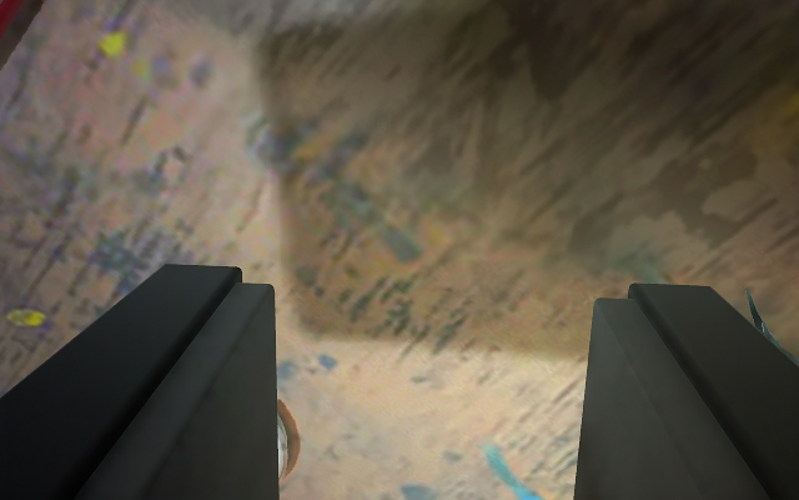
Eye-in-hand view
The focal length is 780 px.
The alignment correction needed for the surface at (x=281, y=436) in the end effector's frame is 0.024 m left and 0.031 m down.
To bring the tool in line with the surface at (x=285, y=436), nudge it left.
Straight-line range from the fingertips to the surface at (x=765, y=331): 0.053 m.
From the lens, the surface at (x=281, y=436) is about 0.128 m away.
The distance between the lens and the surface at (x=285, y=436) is 0.129 m.
